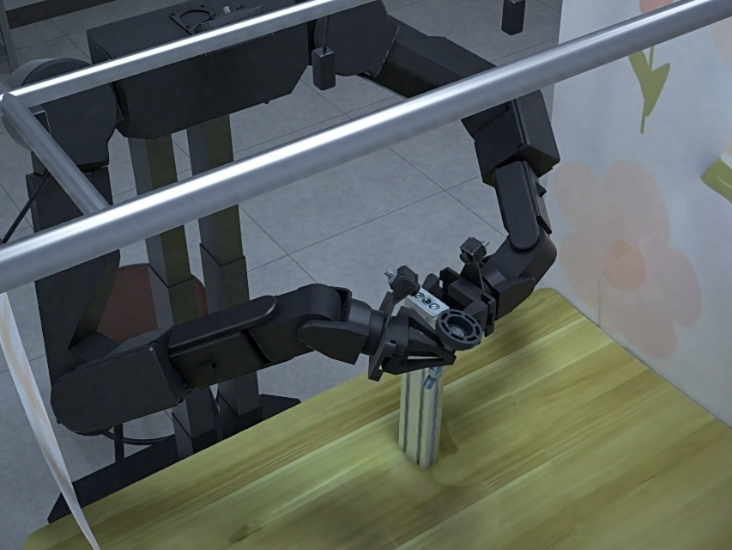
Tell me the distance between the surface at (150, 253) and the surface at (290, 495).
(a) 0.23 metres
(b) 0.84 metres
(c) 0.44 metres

c

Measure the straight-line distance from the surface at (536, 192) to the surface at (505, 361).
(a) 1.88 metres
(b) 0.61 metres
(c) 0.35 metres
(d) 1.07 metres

c

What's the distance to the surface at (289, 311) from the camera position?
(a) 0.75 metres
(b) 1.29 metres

b

